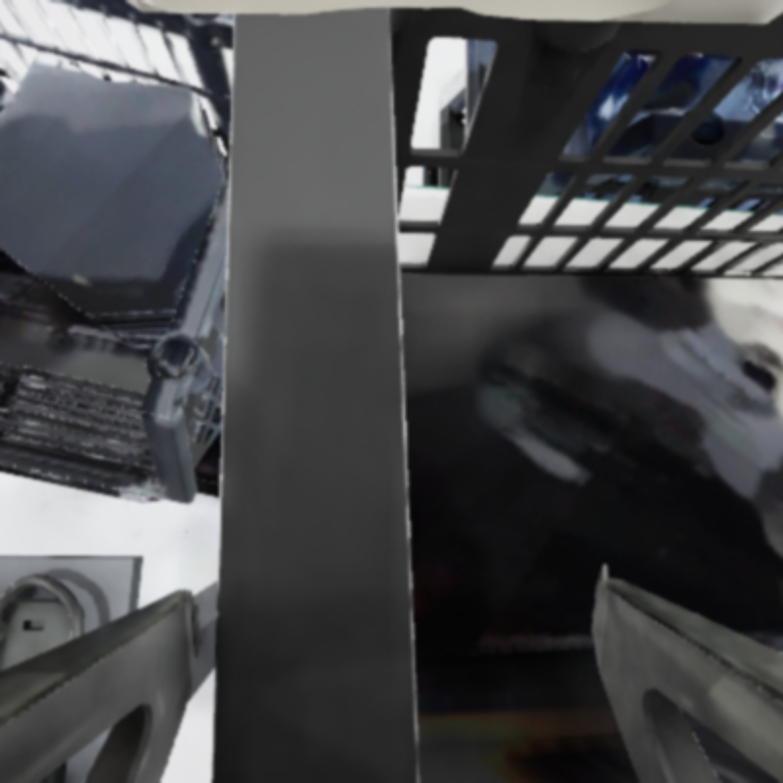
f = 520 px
Compute the distance along the gripper's forward axis from the finger tips to the surface at x=556, y=188. No need to be exact.
About 32 cm
Report the horizontal and vertical correction that brings the gripper in line with the surface at x=556, y=188. No need to be exact.
11 cm to the right, 11 cm up
Relative to the TCP, is the surface at x=6, y=368 off to the right? Write 1 for yes and 0 for no.
0
What's the approach-axis offset to the surface at x=6, y=368 from the fingertips? No need to be exact.
About 29 cm
